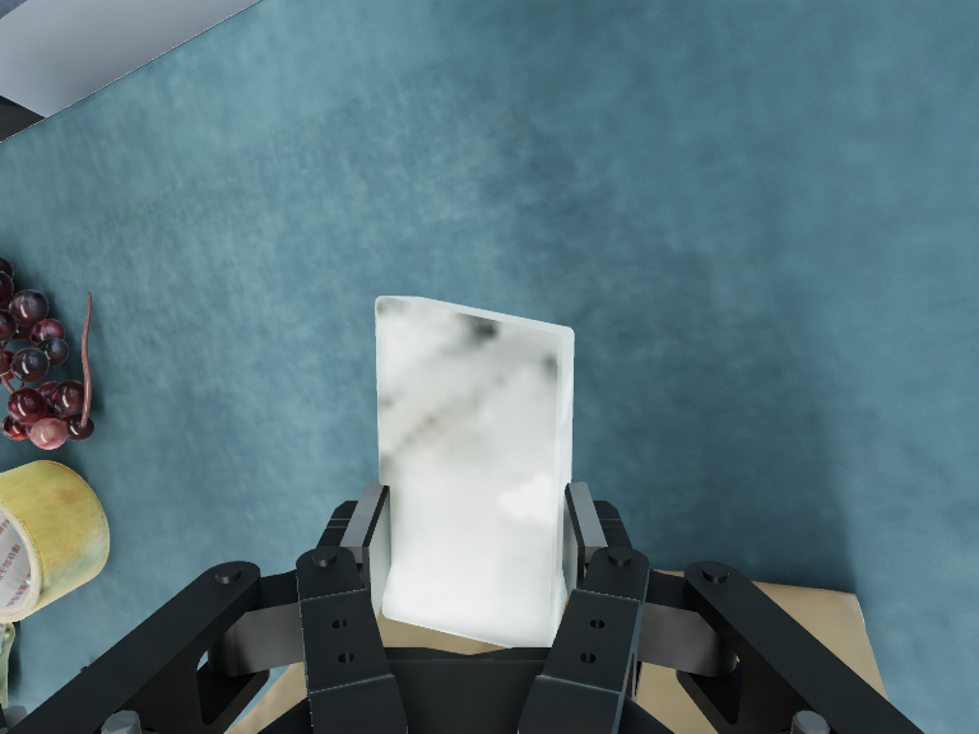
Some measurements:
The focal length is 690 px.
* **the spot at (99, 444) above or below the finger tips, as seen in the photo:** above
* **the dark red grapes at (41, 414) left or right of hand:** left
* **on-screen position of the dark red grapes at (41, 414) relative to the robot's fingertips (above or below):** above
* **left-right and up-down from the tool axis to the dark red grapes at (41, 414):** 269 millimetres left / 48 millimetres down
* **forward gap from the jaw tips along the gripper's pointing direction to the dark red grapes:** 228 millimetres
